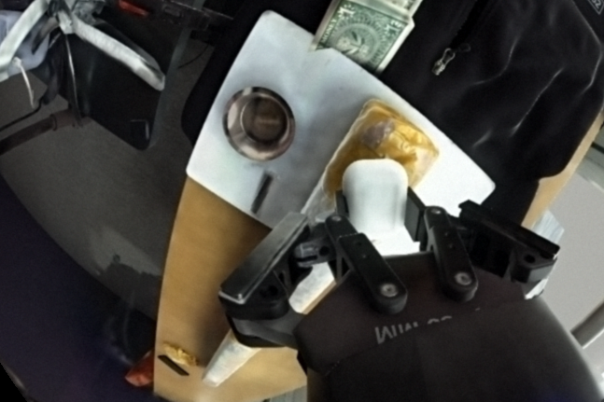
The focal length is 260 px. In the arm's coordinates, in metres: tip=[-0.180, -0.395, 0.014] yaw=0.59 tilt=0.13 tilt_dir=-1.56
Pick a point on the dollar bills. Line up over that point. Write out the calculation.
Dollar bills: at (370, 20)
Going straight down, the gripper lands at: (369, 185)
Offset right in the image ~ 0.006 m
Offset up in the image ~ 0.125 m
Image right, in the arm's axes = (cos(yaw), sin(yaw)) = (cos(0.59), sin(0.59)) = (0.831, 0.556)
Image up, in the arm's axes = (-sin(yaw), cos(yaw)) = (-0.556, 0.831)
Move = offset right * image right + offset up * image up = 0.006 * (0.831, 0.556) + 0.125 * (-0.556, 0.831) = (-0.065, 0.107) m
New position = tip + move = (-0.180, -0.395) + (-0.065, 0.107) = (-0.245, -0.288) m
Distance to move = sqrt((-0.065)**2 + 0.107**2) = 0.125 m
Lined up before the move (within 0.02 m)? 0.125 >= 0.02, so no
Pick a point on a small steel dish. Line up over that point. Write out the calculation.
Small steel dish: at (268, 127)
Going straight down, the gripper lands at: (369, 185)
Offset right in the image ~ -0.088 m
Offset up in the image ~ 0.032 m
Image right, in the arm's axes = (cos(yaw), sin(yaw)) = (cos(0.59), sin(0.59)) = (0.831, 0.556)
Image up, in the arm's axes = (-sin(yaw), cos(yaw)) = (-0.556, 0.831)
Move = offset right * image right + offset up * image up = -0.088 * (0.831, 0.556) + 0.032 * (-0.556, 0.831) = (-0.091, -0.022) m
New position = tip + move = (-0.180, -0.395) + (-0.091, -0.022) = (-0.271, -0.417) m
Distance to move = sqrt((-0.091)**2 + (-0.022)**2) = 0.094 m
Lined up before the move (within 0.02 m)? 0.094 >= 0.02, so no
